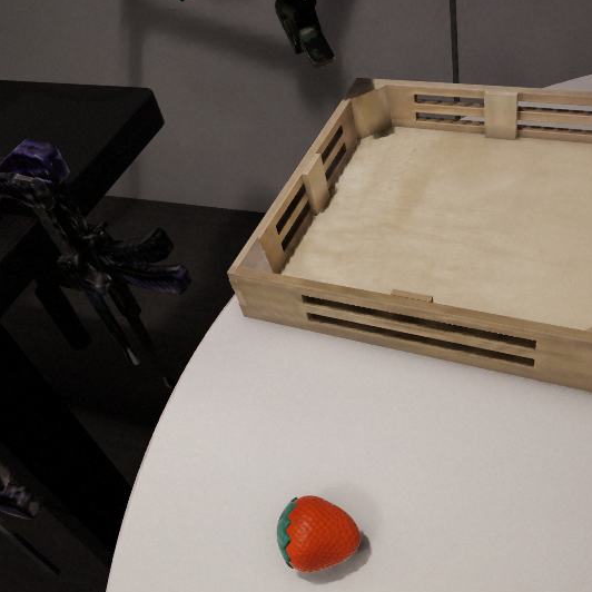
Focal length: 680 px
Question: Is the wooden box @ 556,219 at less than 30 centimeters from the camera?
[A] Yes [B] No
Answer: B

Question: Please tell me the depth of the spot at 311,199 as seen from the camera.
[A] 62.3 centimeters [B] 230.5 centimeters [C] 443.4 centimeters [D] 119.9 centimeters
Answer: A

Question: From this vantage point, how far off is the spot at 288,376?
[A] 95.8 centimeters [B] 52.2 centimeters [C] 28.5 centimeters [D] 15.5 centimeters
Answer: B

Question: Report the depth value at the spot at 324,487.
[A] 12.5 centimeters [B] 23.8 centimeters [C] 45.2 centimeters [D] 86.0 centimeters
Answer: C

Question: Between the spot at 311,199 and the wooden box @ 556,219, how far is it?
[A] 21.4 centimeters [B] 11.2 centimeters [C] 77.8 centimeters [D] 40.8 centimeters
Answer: A

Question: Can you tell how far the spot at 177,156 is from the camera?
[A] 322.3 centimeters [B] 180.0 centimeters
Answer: B

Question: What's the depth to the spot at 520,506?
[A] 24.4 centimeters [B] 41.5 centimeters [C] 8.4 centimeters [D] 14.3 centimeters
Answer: B

